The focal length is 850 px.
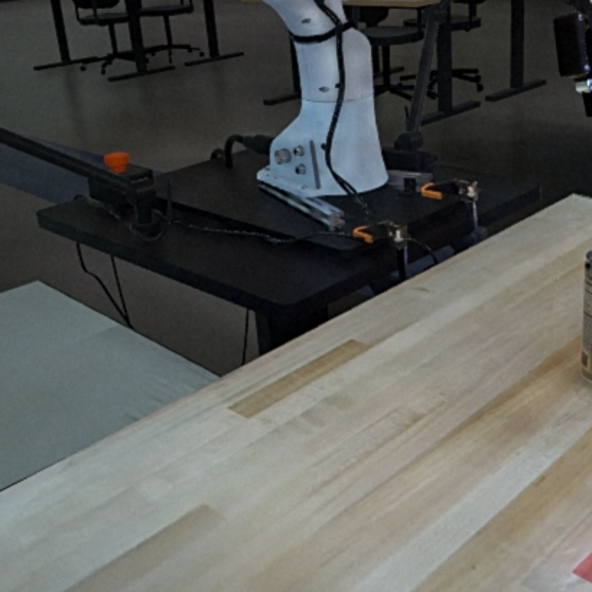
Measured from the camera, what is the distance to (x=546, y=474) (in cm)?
73.5

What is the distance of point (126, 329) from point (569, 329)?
54.7cm

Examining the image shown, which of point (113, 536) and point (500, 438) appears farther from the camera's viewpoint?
point (500, 438)

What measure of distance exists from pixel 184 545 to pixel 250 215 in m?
0.697

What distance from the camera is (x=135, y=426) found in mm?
869

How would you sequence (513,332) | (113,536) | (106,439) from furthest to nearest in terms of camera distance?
(513,332) → (106,439) → (113,536)

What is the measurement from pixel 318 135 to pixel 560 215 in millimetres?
404

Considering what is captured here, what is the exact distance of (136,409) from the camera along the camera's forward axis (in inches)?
36.22

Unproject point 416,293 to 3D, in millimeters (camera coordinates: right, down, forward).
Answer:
(156, -3, 1093)

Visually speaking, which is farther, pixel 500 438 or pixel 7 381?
pixel 7 381

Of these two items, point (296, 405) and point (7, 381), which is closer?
point (296, 405)

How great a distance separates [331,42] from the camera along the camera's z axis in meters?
1.198

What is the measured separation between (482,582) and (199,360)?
77.07 inches

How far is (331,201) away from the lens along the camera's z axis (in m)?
1.353

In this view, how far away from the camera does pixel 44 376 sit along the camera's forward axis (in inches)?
39.61

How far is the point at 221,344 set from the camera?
262.2cm

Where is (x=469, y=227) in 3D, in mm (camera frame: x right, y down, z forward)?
(265, -104, 1275)

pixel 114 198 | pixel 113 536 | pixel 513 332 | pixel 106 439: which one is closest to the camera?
pixel 113 536

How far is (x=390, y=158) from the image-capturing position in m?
1.456

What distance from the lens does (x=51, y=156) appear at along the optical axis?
129.7 centimetres

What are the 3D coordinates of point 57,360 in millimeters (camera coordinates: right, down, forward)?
(-284, 76, 1039)

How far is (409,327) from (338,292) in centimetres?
12.8

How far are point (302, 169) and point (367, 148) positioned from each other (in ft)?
0.349
